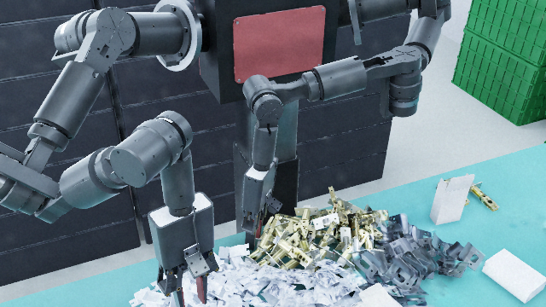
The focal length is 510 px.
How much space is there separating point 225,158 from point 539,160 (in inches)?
45.75

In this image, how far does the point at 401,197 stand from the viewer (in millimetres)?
1375

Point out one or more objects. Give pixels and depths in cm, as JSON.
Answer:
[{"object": "white box", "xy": [530, 286], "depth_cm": 109.0}, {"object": "dark grey strike plate", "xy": [448, 263], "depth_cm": 116.2}]

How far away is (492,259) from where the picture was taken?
45.28 inches

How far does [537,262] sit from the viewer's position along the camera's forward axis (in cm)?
119.3

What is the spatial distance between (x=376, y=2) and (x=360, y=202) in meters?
0.52

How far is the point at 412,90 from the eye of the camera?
1.08 metres

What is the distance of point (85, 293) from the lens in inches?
43.36

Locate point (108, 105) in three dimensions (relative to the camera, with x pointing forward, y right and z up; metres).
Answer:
(1.779, -0.574, 0.169)

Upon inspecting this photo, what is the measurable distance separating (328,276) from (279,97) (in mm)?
393

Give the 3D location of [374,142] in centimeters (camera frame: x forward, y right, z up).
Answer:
(244.1, 48.9, 5.1)

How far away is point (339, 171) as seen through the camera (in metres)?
2.45

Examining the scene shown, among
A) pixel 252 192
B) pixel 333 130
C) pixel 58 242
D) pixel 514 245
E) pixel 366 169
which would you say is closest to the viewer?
pixel 252 192

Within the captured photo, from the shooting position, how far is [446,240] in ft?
4.09

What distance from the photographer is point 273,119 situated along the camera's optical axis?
1.01m

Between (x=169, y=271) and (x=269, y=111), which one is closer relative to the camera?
(x=169, y=271)

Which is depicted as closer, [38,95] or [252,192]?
[252,192]

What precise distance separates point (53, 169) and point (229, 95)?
0.92 m
